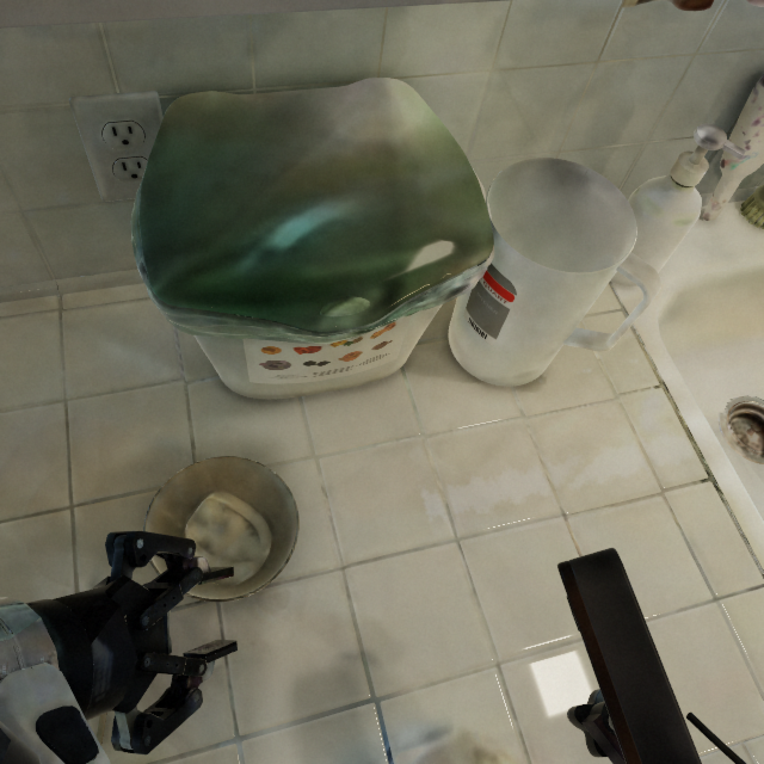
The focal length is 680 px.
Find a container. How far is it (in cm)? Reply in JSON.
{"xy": [215, 328], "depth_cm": 53.3}
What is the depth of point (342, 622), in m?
0.598
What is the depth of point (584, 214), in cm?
65.3
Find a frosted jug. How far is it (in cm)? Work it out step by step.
Position in the image: (575, 250)
Edges: (534, 379), (593, 170)
Size in pixels = √((593 - 534)² + (379 - 170)²) = 217 px
Physical size ≈ 21.6 cm
Depth = focal length · physical size / size in pixels = 680 · 21.6 / 217 = 67.7 cm
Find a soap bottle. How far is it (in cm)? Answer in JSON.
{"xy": [658, 223], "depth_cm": 73.4}
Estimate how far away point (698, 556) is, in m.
0.665
